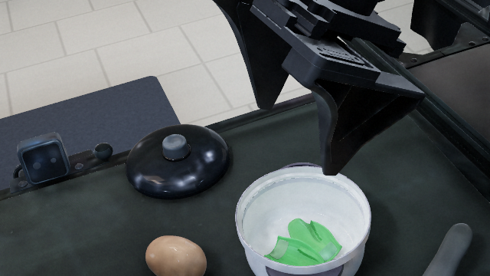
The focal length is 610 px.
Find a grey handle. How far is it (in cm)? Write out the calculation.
Location: (453, 257)
Opposite edges: (439, 246), (461, 259)
Size in pixels = √((461 − 439)² + (259 − 246)²) = 26 px
Real size ≈ 2.0 cm
Depth = focal length × real size ÷ size in pixels = 610 × 2.0 ÷ 26 = 46.9 cm
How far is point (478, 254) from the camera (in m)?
0.547
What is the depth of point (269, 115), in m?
0.730
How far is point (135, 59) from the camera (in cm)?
228.8
